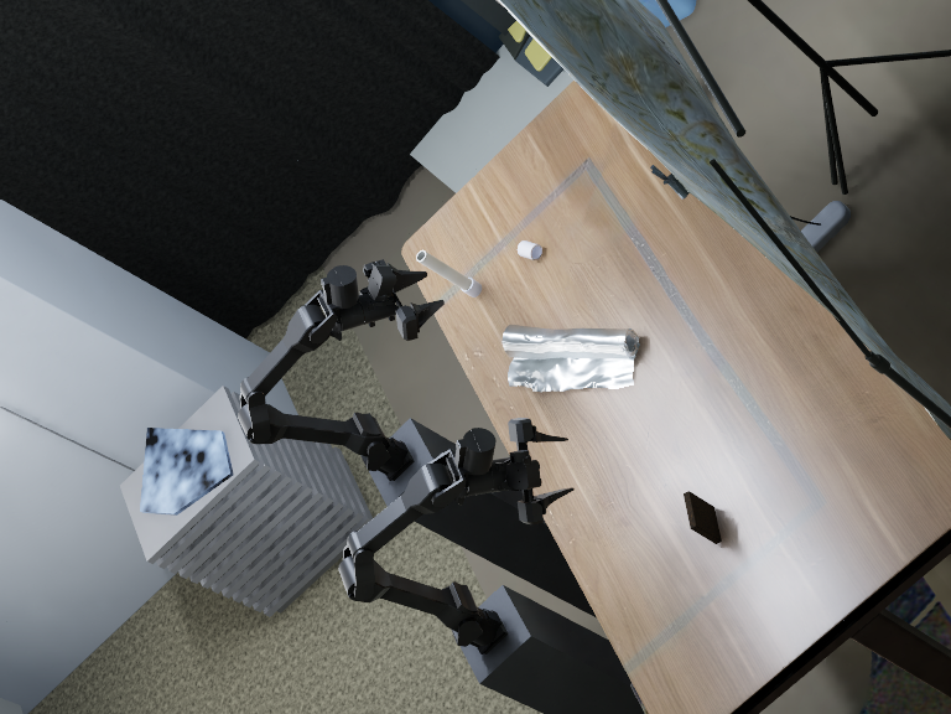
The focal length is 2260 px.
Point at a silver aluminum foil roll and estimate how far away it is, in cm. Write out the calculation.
Pixel: (541, 351)
Edge pixels: (569, 389), (571, 328)
Span in the image = √((571 - 569)² + (389 - 328)²) = 61 px
Actual span ≈ 11.9 cm
Depth = focal length × actual span / span in the image = 2260 × 11.9 / 61 = 440.9 cm
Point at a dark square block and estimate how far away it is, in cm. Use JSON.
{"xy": [700, 518], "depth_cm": 404.5}
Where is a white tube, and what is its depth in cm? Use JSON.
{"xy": [451, 274], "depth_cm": 466.1}
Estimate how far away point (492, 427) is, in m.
5.853
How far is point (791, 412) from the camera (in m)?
4.094
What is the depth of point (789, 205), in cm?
551.7
